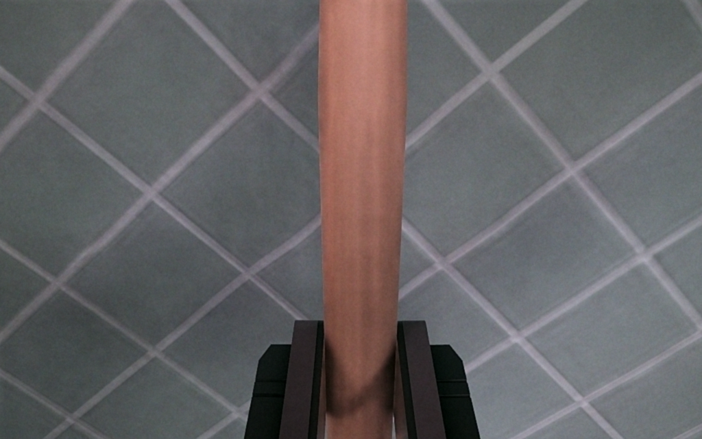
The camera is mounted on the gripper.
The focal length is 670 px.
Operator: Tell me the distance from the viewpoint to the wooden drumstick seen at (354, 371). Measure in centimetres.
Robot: 13.7
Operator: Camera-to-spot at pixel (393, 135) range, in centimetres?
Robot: 11.2
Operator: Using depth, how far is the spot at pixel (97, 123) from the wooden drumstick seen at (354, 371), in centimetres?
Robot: 10.6
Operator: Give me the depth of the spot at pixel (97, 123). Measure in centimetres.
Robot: 18.8
